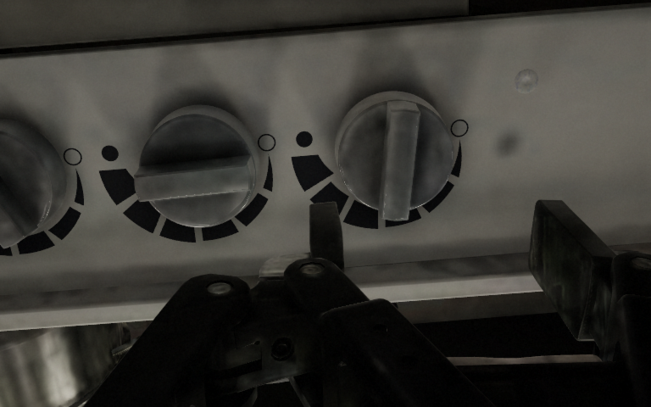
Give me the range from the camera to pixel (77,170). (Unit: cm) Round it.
22 cm.
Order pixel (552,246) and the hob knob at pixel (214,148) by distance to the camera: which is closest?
Pixel (552,246).
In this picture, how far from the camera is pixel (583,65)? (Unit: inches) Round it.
8 in.
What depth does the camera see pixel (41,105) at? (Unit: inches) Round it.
8 in.
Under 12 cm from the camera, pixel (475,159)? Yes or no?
No.
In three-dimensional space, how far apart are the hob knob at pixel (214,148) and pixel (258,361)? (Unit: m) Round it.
0.10 m.
